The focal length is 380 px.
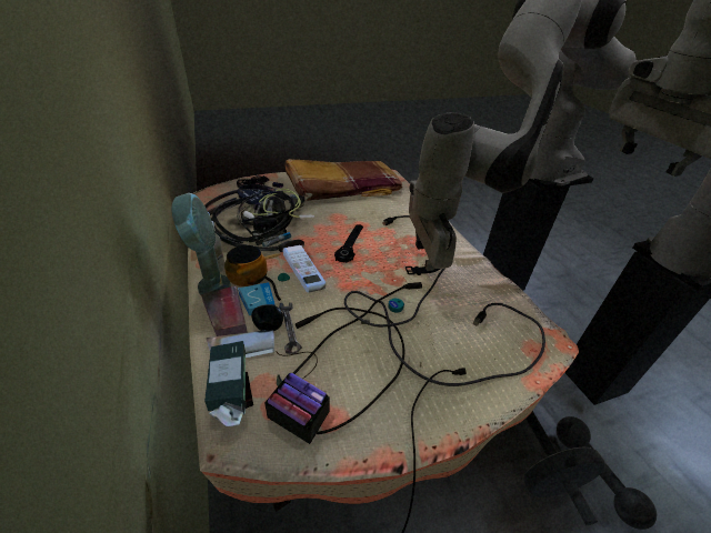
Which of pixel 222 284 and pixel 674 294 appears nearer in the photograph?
pixel 222 284

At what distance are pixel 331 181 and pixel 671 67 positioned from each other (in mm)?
770

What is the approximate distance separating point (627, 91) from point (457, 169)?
1.031ft

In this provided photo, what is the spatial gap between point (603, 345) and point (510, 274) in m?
0.44

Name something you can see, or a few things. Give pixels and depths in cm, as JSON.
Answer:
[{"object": "folded checked cloth", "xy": [313, 183], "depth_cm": 109.0}, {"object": "dark dumbbell", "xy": [631, 512], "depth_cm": 87.0}, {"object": "pale green mini fan", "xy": [200, 228], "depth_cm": 65.0}, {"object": "white remote control", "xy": [294, 253], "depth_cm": 85.0}, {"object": "battery pack", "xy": [302, 399], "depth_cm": 53.8}, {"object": "barbell", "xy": [580, 466], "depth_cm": 84.4}]

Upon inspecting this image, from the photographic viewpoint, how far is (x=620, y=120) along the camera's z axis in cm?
66.8

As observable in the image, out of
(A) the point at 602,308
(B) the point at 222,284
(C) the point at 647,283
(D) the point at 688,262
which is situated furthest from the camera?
(A) the point at 602,308

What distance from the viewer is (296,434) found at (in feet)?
1.78

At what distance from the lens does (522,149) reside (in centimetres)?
65.1

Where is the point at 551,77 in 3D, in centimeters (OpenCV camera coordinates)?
(35.0, -33.8, 67.7)

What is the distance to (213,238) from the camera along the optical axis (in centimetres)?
70.5

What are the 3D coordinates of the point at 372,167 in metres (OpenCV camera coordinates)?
(0.055, -0.320, 1.221)

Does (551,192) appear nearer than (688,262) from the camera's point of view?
No

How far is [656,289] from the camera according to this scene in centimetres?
92.2

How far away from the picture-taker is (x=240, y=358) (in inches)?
23.47

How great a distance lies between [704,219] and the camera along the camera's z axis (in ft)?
2.67

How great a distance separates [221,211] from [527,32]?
0.78m

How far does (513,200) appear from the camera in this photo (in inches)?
52.36
